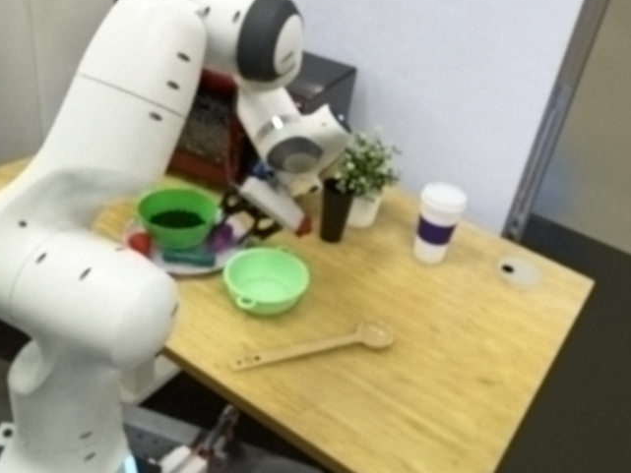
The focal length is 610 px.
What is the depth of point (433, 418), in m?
0.995
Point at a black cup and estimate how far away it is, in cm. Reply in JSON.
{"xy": [339, 204], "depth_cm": 130.2}
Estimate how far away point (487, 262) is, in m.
1.410
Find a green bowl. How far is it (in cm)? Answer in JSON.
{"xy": [196, 234], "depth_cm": 121.7}
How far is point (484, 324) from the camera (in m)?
1.219
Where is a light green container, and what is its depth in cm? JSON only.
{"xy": [245, 272], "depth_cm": 120.2}
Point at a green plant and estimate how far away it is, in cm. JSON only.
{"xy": [364, 203], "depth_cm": 139.4}
